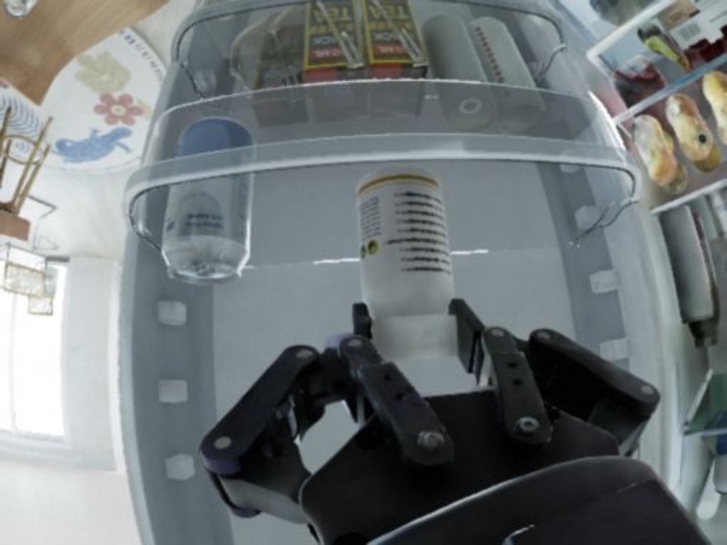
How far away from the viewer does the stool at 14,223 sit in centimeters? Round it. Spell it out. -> one hundred seven centimetres
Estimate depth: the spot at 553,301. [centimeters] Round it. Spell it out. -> thirty centimetres
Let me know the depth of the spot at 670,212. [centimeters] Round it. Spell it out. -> thirty-five centimetres
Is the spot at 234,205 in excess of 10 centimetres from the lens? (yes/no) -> yes
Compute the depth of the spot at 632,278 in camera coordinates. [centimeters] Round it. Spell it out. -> twenty-three centimetres
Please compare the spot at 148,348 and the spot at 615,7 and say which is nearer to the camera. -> the spot at 148,348
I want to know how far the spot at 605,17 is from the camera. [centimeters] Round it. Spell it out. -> forty-eight centimetres
